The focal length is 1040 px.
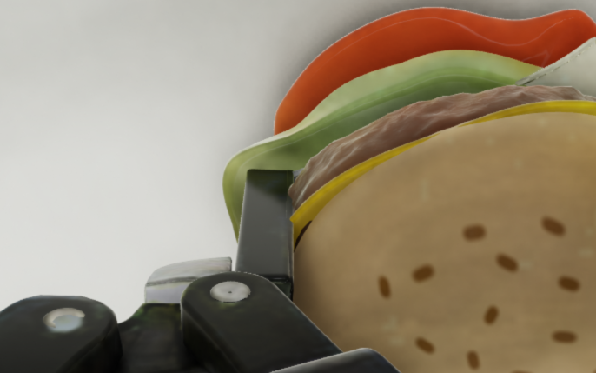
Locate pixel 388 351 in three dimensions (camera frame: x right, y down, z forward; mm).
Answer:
(11, 20, 130)

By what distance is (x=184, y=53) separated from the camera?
0.180 m

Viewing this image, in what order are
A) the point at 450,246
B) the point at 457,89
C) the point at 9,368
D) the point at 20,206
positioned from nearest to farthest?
the point at 9,368
the point at 450,246
the point at 457,89
the point at 20,206

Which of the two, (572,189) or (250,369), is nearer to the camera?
(250,369)

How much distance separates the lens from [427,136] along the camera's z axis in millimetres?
137

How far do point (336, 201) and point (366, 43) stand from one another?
0.117ft

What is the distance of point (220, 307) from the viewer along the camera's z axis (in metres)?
0.116

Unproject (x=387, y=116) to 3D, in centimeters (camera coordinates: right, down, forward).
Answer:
(1.2, -1.0, 14.6)

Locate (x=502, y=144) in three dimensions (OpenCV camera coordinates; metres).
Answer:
(0.025, -0.005, 0.131)

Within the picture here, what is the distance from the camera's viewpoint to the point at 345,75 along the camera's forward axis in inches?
6.49

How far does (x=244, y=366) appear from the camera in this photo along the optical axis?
10.6 centimetres

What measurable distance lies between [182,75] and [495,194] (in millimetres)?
73

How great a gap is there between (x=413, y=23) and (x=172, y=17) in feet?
0.139

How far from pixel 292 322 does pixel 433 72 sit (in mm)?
54

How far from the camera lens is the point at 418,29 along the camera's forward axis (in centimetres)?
16.3

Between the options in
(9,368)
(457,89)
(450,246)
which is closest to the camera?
(9,368)

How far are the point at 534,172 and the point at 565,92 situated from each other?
2.2cm

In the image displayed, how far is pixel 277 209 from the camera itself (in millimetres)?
146

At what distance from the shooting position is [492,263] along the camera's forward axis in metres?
0.125

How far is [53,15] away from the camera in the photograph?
0.177m

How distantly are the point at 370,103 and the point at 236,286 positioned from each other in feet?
0.144

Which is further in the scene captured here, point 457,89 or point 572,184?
point 457,89

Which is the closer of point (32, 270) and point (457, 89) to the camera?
point (457, 89)
